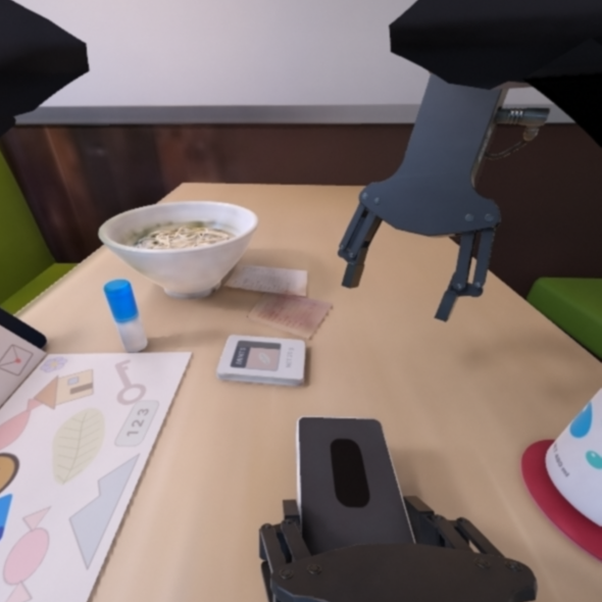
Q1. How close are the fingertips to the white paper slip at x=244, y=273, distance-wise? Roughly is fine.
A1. 38cm

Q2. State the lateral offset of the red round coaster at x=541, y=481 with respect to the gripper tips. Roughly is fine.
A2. 15cm to the right

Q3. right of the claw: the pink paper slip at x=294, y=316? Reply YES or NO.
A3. NO

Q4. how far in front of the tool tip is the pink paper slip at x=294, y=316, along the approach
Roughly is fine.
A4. 21cm

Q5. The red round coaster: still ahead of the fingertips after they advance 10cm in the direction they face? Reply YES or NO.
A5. NO

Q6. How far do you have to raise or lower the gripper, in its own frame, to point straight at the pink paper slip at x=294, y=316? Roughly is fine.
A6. 15cm up

